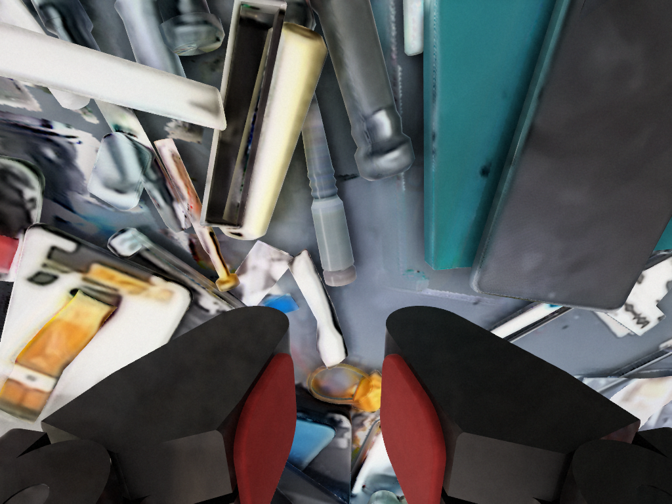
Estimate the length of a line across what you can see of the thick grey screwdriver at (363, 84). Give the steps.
Physical span: about 1.8 cm
Opposite edges: (341, 91), (389, 77)
Span in the image = sqrt((389 - 341)^2 + (91 - 77)^2) = 50 px
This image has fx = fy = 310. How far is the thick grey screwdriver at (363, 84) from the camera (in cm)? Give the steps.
Distance = focal length * physical span / span in the image = 310 * 1.8 / 50 = 11.2 cm
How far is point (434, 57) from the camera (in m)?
0.111
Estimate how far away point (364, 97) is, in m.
0.114
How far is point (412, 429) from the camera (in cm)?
7.1
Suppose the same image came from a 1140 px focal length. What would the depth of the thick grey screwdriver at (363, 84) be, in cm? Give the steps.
Distance = focal length * physical span / span in the image = 1140 * 1.8 / 50 = 41.0 cm
